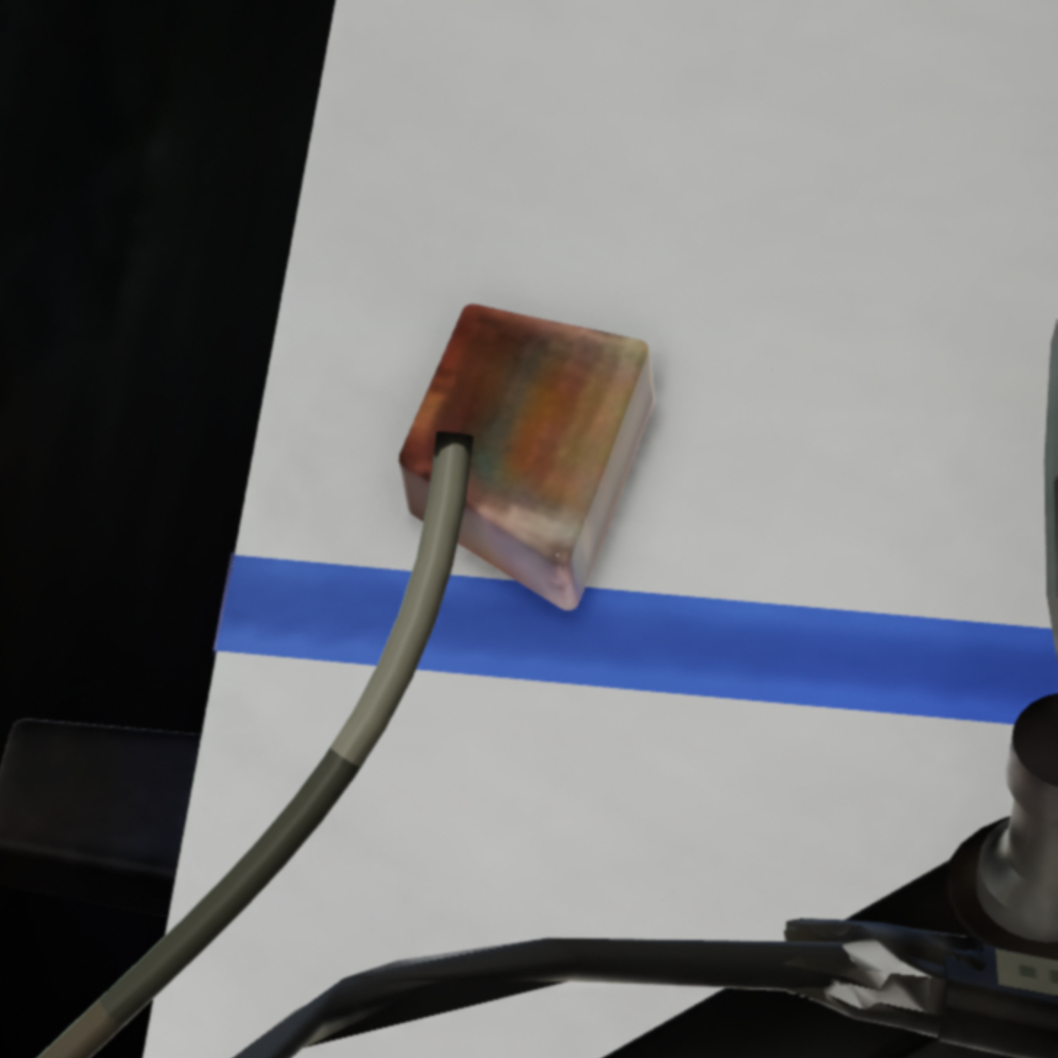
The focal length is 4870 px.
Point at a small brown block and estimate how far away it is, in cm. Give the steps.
Pixel: (551, 483)
Edges: (421, 405), (625, 483)
Size in pixels = sqrt((625 - 421)^2 + (483 - 405)^2) = 218 px
Real size: about 4.2 cm
Distance = focal length * real size / size in pixels = 4870 * 4.2 / 218 = 93.8 cm
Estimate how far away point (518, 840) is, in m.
0.88
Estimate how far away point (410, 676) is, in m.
0.49
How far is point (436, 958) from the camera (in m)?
0.47
